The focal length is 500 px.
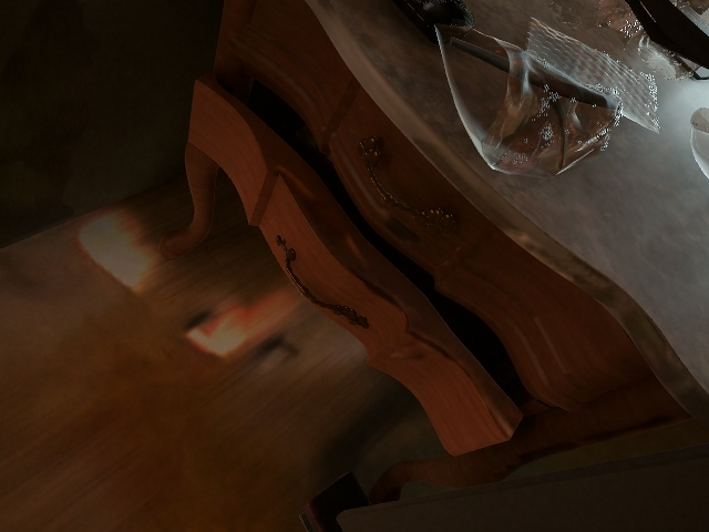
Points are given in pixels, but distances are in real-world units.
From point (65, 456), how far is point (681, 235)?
717 millimetres

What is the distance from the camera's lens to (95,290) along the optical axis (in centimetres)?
74.3

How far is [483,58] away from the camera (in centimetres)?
29.5

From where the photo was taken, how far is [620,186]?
384 millimetres

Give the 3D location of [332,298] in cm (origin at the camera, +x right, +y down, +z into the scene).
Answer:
(-2.1, 3.1, 47.0)

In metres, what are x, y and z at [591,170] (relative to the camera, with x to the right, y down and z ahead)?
(0.177, -0.072, 0.380)

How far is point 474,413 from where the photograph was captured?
0.430 meters

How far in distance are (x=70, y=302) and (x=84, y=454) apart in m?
0.222

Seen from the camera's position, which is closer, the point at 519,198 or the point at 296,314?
the point at 519,198

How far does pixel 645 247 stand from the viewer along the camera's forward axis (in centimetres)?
35.7

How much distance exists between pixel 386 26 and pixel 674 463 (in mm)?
358

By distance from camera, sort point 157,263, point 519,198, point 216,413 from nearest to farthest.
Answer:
point 519,198
point 216,413
point 157,263

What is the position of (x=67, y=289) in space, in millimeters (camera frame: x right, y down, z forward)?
(-430, 36, 728)

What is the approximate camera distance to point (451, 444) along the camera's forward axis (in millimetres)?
470

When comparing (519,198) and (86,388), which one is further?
(86,388)

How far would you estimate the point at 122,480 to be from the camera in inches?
25.16

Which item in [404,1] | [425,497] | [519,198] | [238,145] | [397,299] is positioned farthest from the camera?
[238,145]

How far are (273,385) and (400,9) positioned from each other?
572 mm

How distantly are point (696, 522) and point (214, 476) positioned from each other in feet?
2.266

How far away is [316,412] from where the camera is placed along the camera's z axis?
2.560 feet

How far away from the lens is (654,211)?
0.384m

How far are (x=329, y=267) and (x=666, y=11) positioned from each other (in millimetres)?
308

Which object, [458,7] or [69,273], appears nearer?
[458,7]
